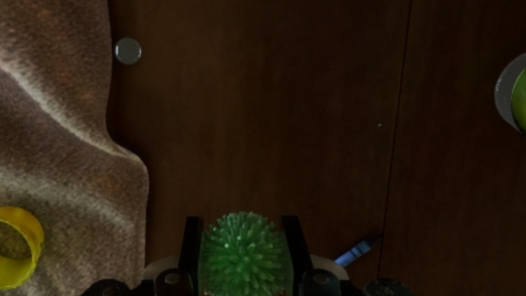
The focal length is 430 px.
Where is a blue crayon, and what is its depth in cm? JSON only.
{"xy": [346, 259], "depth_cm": 33.8}
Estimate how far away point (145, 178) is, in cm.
31.9
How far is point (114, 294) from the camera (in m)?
0.130
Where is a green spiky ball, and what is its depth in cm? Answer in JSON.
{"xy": [248, 267], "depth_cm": 16.1}
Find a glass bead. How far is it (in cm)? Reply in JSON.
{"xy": [125, 49], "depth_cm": 29.5}
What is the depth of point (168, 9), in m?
0.296
